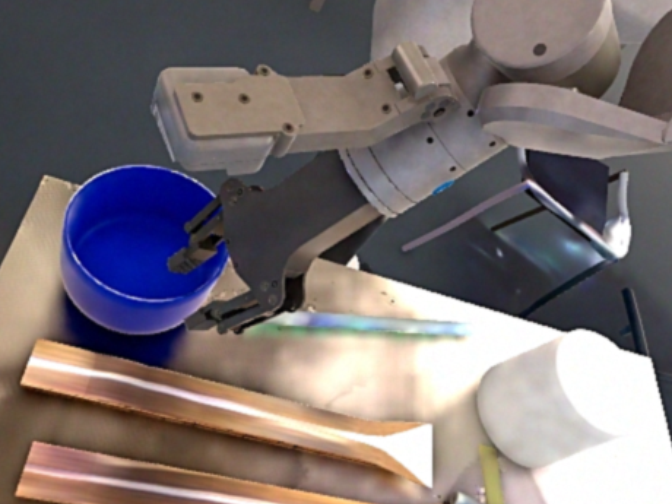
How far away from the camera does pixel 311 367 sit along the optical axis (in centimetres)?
50.7

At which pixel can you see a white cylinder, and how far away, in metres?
(596, 401), 0.482 metres

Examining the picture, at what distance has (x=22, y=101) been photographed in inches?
60.18

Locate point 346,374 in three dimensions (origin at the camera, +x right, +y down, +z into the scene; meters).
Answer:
(0.009, 0.105, 0.517)

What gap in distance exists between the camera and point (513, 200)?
2.175 m

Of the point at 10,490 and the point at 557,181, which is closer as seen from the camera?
the point at 10,490

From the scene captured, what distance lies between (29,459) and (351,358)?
258 mm

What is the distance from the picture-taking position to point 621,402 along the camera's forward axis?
1.618 feet

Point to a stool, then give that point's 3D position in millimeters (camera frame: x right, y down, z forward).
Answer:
(554, 180), at (507, -166, 1410)

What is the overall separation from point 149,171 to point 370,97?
0.239m

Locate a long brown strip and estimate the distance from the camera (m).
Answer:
(212, 414), 0.437 m

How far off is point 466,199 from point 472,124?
1.821 m

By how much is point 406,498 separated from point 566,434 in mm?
139

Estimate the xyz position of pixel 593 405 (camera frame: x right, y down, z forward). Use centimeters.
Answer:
(20.3, 12.1, 47.9)

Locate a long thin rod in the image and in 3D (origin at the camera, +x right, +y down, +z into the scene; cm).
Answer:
(462, 327), at (12.1, 7.3, 58.2)

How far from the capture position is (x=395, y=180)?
31.2 centimetres

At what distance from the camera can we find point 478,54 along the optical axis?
278 millimetres

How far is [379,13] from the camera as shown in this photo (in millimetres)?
614

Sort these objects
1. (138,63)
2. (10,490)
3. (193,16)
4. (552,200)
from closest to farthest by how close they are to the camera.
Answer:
(10,490) < (552,200) < (138,63) < (193,16)

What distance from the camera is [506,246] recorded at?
6.666 feet

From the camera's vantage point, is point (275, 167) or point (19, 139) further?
point (275, 167)
